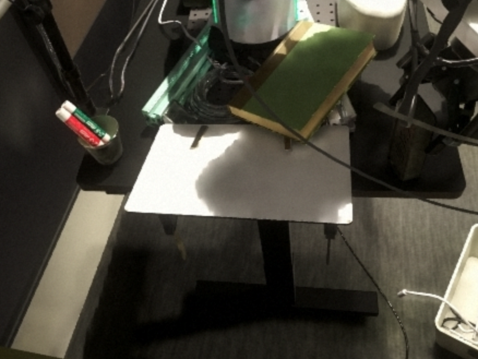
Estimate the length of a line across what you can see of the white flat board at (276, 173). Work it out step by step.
Physical span ~ 30.0 cm
Edge pixels: (143, 166), (351, 178)
Span in pixels = sqrt((351 - 143)**2 + (178 - 166)**2) = 208 px
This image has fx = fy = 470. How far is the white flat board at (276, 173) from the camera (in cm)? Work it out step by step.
Distance = focal length * physical span / span in pixels = 470 * 30.0 / 208 = 67.8 cm
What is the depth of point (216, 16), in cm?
86.9
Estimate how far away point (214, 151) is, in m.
0.723
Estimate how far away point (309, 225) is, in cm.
176.3
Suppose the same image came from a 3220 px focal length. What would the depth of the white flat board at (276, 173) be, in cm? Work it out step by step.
Distance = focal length * physical span / span in pixels = 3220 * 30.0 / 208 = 464.4 cm
